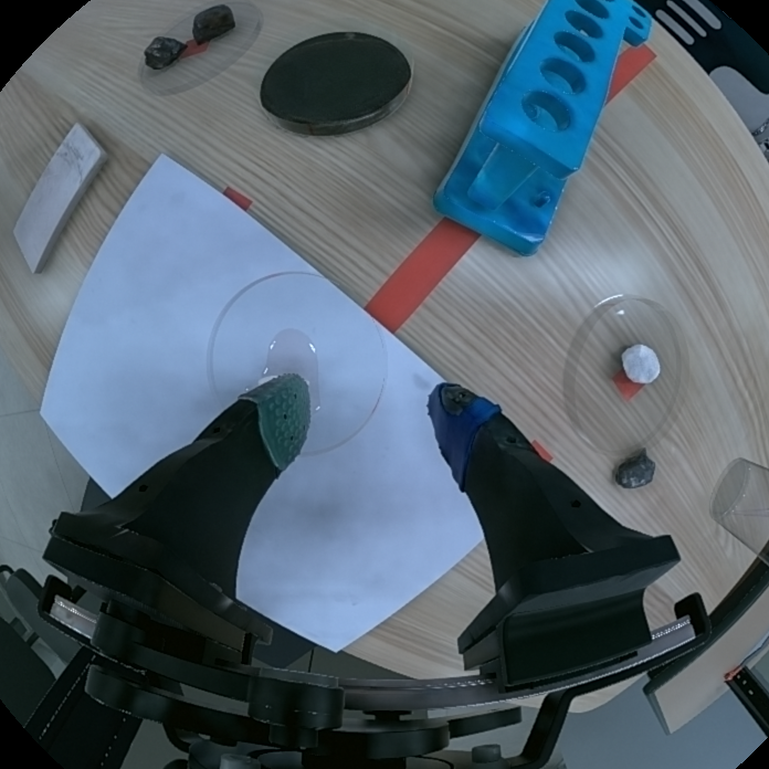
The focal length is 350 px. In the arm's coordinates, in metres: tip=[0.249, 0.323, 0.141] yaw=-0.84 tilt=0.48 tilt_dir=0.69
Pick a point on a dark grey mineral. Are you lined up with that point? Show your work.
Dark grey mineral: at (635, 467)
Where the gripper would land: (374, 362)
Gap right in the image ≈ 0.162 m
Gap up in the image ≈ -0.062 m
Image right, in the arm's axes = (cos(yaw), sin(yaw)) = (cos(-0.84), sin(-0.84)) = (0.667, -0.745)
Image up, in the arm's axes = (-sin(yaw), cos(yaw)) = (0.745, 0.667)
Move = gap right × image right + gap up × image up = 0.162 × (0.667, -0.745) + (-0.062) × (0.745, 0.667) = (0.062, -0.162) m
Target = tip + move = (0.249, 0.323) + (0.062, -0.162) = (0.311, 0.161) m
Length of the move = √(0.062² + (-0.162)²) = 0.173 m
Lined up (within 0.02 m)? 0.173 ≥ 0.02, so no
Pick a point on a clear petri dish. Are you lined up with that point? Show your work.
Clear petri dish: at (612, 431)
Where the gripper would land: (374, 362)
Gap right in the image ≈ 0.142 m
Gap up in the image ≈ -0.039 m
Image right, in the arm's axes = (cos(yaw), sin(yaw)) = (cos(-0.84), sin(-0.84)) = (0.667, -0.745)
Image up, in the arm's axes = (-sin(yaw), cos(yaw)) = (0.745, 0.667)
Move = gap right × image right + gap up × image up = 0.142 × (0.667, -0.745) + (-0.039) × (0.745, 0.667) = (0.066, -0.132) m
Target = tip + move = (0.249, 0.323) + (0.066, -0.132) = (0.315, 0.191) m
Length of the move = √(0.066² + (-0.132)²) = 0.148 m
Lined up (within 0.02 m)? 0.148 ≥ 0.02, so no
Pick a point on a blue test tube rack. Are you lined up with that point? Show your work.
Blue test tube rack: at (550, 106)
Where the gripper would land: (374, 362)
Gap right in the image ≈ 0.062 m
Gap up in the image ≈ 0.103 m
Image right, in the arm's axes = (cos(yaw), sin(yaw)) = (cos(-0.84), sin(-0.84)) = (0.667, -0.745)
Image up, in the arm's axes = (-sin(yaw), cos(yaw)) = (0.745, 0.667)
Move = gap right × image right + gap up × image up = 0.062 × (0.667, -0.745) + 0.103 × (0.745, 0.667) = (0.118, 0.023) m
Target = tip + move = (0.249, 0.323) + (0.118, 0.023) = (0.367, 0.346) m
Length of the move = √(0.118² + 0.023²) = 0.120 m
Lined up (within 0.02 m)? 0.120 ≥ 0.02, so no
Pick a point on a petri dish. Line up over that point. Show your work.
Petri dish: at (302, 94)
Where the gripper would land: (374, 362)
Gap right in the image ≈ -0.042 m
Gap up in the image ≈ 0.151 m
Image right, in the arm's axes = (cos(yaw), sin(yaw)) = (cos(-0.84), sin(-0.84)) = (0.667, -0.745)
Image up, in the arm's axes = (-sin(yaw), cos(yaw)) = (0.745, 0.667)
Move = gap right × image right + gap up × image up = -0.042 × (0.667, -0.745) + 0.151 × (0.745, 0.667) = (0.084, 0.132) m
Target = tip + move = (0.249, 0.323) + (0.084, 0.132) = (0.333, 0.455) m
Length of the move = √(0.084² + 0.132²) = 0.156 m
Lined up before the move (within 0.02 m)? 0.156 ≥ 0.02, so no
